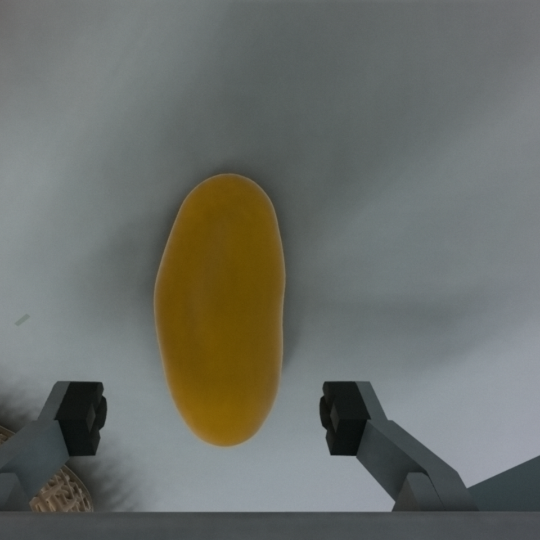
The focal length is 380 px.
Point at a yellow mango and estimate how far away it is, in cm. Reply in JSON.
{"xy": [211, 307], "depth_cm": 13.7}
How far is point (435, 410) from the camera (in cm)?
22.7
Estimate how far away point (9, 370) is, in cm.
21.3
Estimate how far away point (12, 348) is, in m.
0.205
